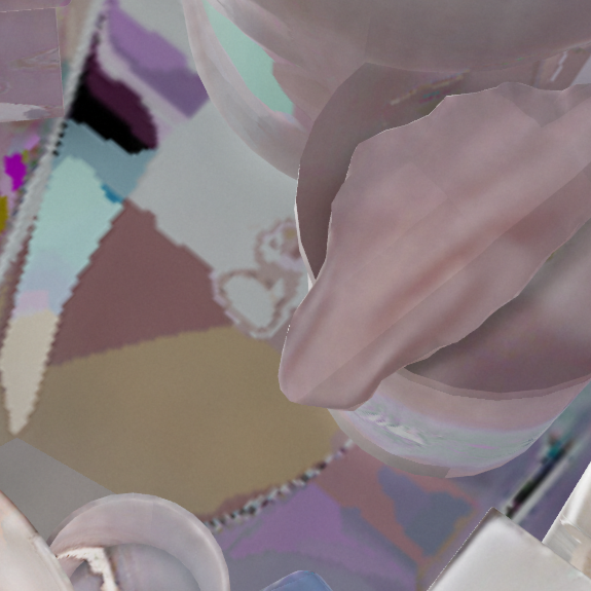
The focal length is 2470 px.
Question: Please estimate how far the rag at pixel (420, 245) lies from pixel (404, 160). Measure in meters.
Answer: 0.05

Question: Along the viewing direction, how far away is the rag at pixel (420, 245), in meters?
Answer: 1.33

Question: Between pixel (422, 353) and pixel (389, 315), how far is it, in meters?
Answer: 0.03

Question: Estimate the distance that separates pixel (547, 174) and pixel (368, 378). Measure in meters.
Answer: 0.15

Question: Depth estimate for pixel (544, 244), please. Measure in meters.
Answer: 1.34

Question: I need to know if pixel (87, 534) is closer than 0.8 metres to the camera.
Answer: Nope.

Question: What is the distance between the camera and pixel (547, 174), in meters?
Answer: 1.35

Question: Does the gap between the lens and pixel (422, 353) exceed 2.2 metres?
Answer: Nope.

